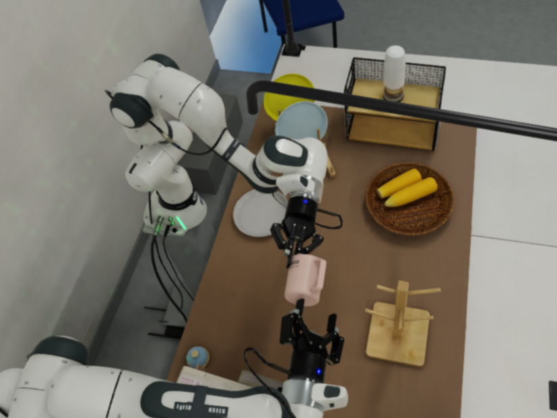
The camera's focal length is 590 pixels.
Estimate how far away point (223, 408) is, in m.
1.004
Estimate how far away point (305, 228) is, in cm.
139.4
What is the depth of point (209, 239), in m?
2.269
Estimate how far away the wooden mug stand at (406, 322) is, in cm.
163.8
